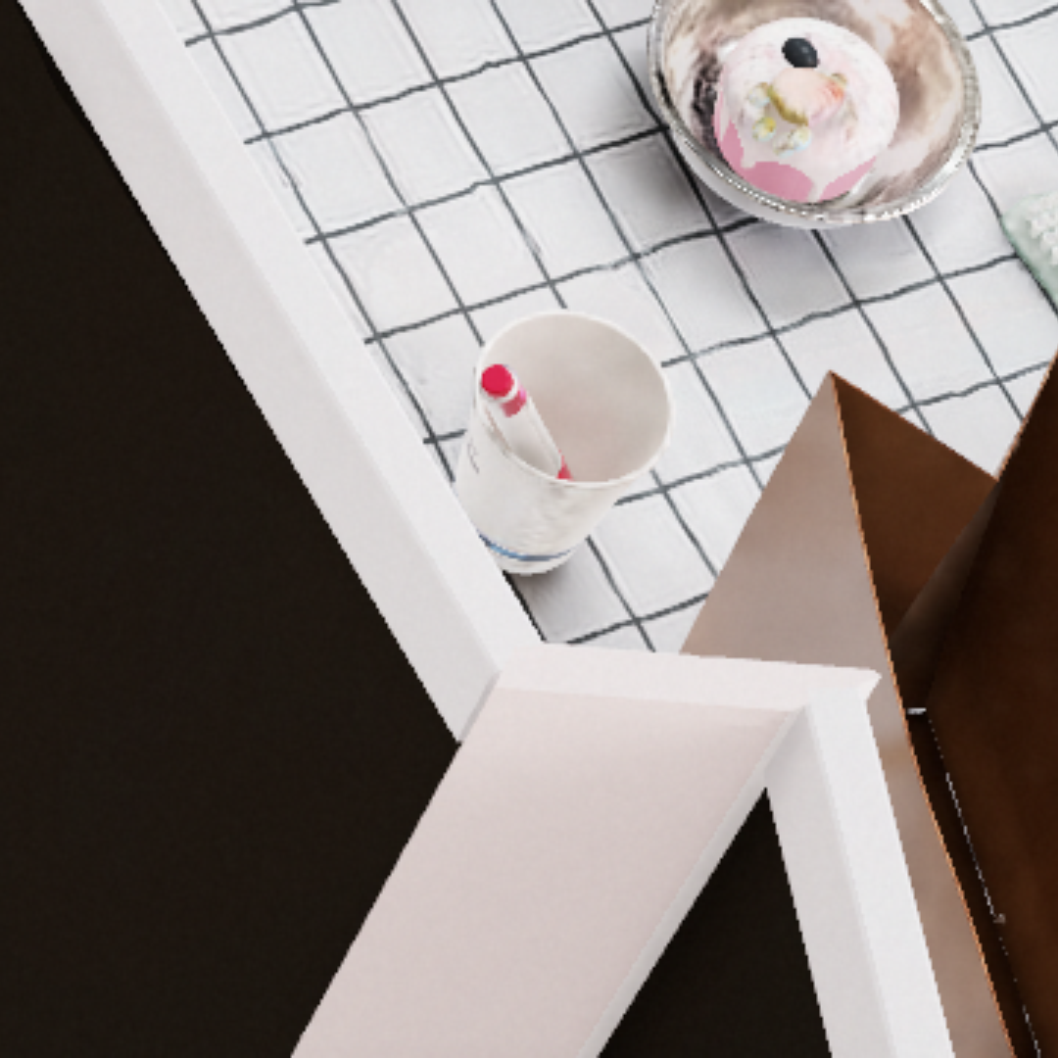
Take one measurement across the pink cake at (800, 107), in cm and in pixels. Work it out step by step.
Real size ≈ 6.9 cm
Opposite edges: (722, 69), (883, 149)
Size in the image = √((883 − 722)² + (149 − 69)²) = 180 px
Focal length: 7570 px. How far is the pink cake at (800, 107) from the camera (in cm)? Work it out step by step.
Distance = focal length × real size / size in the image = 7570 × 6.9 / 180 = 290.2 cm
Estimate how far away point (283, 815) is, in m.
1.64
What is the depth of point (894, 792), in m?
2.52
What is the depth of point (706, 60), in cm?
295.1
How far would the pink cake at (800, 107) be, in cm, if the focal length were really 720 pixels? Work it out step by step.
Distance = focal length × real size / size in the image = 720 × 6.9 / 180 = 27.6 cm
